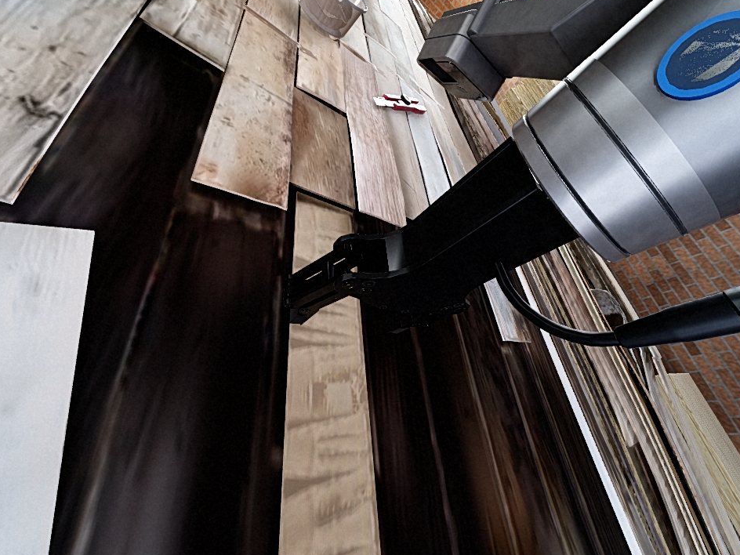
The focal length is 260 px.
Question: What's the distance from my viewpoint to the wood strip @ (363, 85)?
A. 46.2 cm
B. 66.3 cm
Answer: A

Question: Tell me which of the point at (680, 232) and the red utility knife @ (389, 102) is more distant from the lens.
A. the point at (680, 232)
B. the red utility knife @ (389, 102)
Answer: B

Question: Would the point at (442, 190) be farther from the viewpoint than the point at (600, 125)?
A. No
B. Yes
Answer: B

